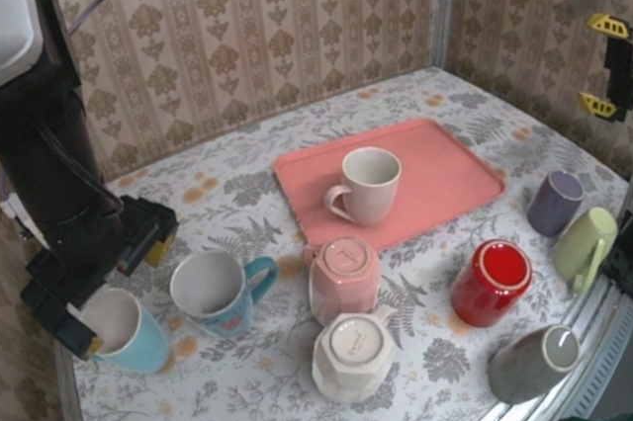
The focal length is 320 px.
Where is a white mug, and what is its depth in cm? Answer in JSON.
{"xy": [347, 363], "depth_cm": 22.3}
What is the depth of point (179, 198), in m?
0.56
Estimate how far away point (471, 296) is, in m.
0.31
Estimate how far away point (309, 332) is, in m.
0.35
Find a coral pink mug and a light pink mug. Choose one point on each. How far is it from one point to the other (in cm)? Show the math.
Coral pink mug: pixel (340, 286), depth ≈ 28.9 cm
Light pink mug: pixel (369, 200), depth ≈ 40.6 cm
Difference across the image ≈ 9.1 cm
Depth difference = 40.6 − 28.9 = 11.7 cm
Distance = √(difference across the image² + depth difference²) = √(9.1² + 11.7²) = 14.8 cm
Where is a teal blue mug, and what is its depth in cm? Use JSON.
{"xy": [211, 300], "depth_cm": 37.0}
